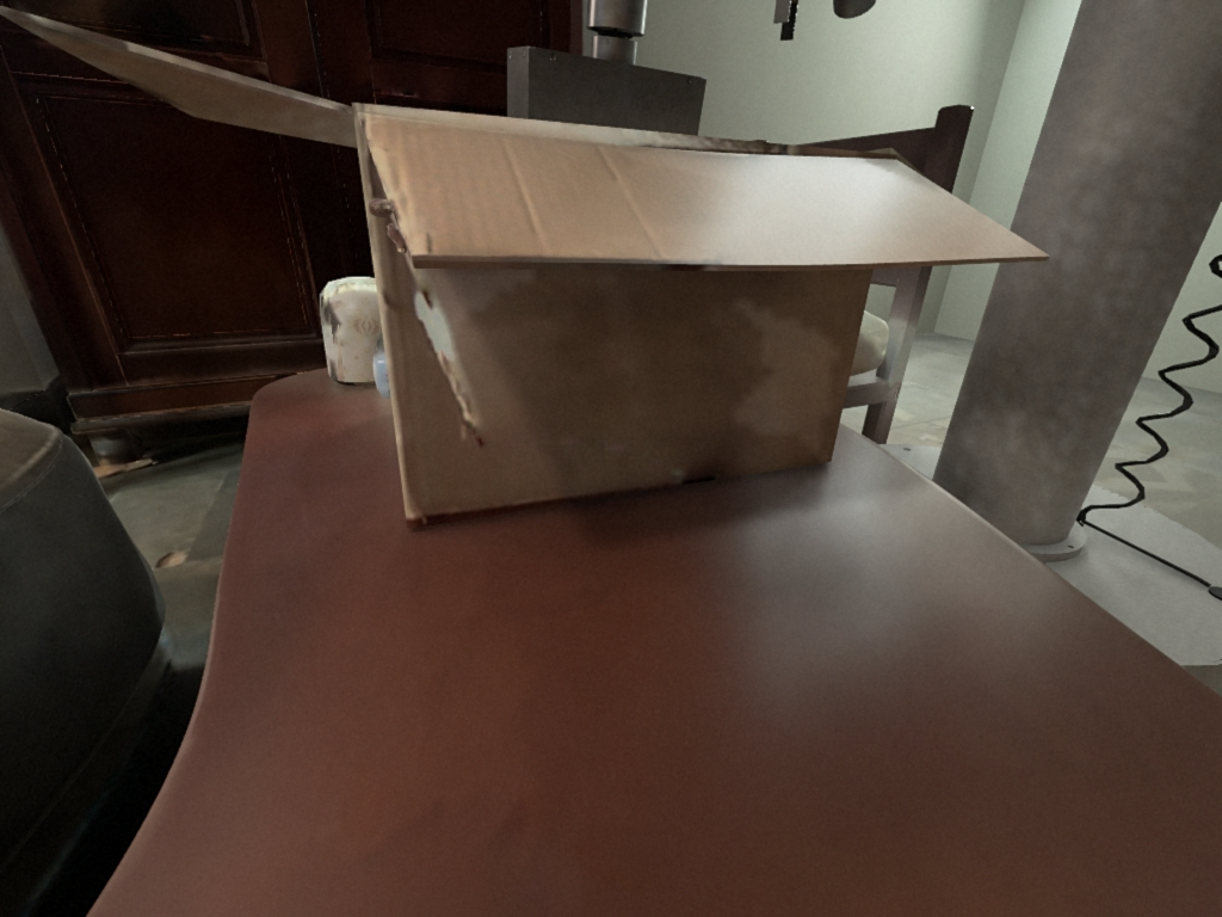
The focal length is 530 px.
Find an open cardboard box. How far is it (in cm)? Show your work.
Location: (580, 302)
Endpoints: (462, 520), (526, 119)
Apparent size = sqrt((526 - 462)^2 + (520 - 119)^2) = 406 px
True size: about 30.7 cm
Distance from the camera = focal length * true size / apparent size = 530 * 30.7 / 406 = 40.1 cm
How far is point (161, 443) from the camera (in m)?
1.57
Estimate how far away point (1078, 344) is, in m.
0.54
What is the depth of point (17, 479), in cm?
53.5
